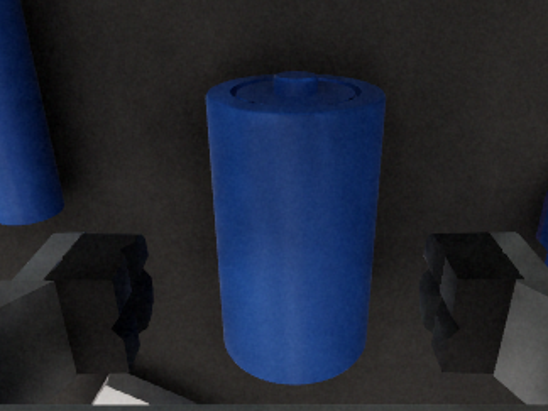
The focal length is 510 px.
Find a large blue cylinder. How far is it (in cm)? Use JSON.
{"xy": [298, 276], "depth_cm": 9.3}
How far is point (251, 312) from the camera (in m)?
0.100
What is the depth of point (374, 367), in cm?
15.0
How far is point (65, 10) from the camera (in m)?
0.107
